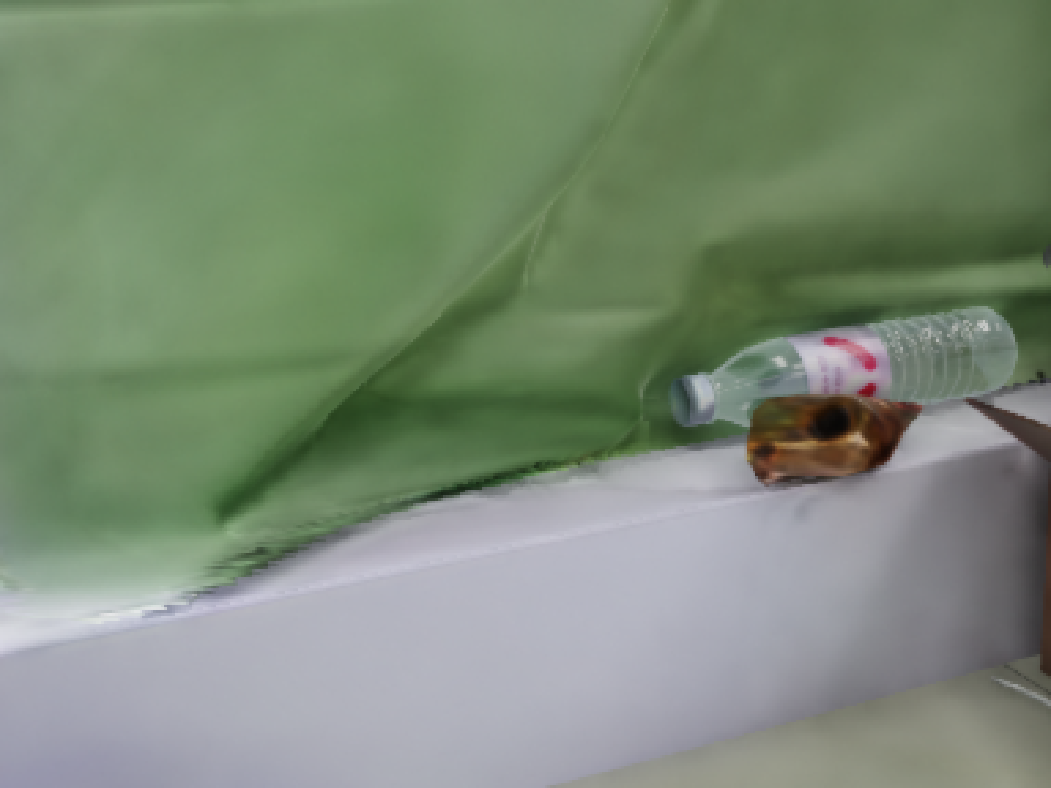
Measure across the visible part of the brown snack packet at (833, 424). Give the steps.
Physical span ≈ 4.8 cm
Edges: (829, 394), (840, 475)
Span in pixels = √((840 - 829)² + (475 - 394)²) = 82 px
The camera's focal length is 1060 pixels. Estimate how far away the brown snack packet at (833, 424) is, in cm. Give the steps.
Distance from the camera = focal length · physical span / span in pixels = 1060 · 4.8 / 82 = 62.0 cm
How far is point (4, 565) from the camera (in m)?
0.56
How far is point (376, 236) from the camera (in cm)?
53.7
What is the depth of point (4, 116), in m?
0.48
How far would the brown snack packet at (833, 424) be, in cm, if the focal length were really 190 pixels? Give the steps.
Distance from the camera = focal length · physical span / span in pixels = 190 · 4.8 / 82 = 11.1 cm
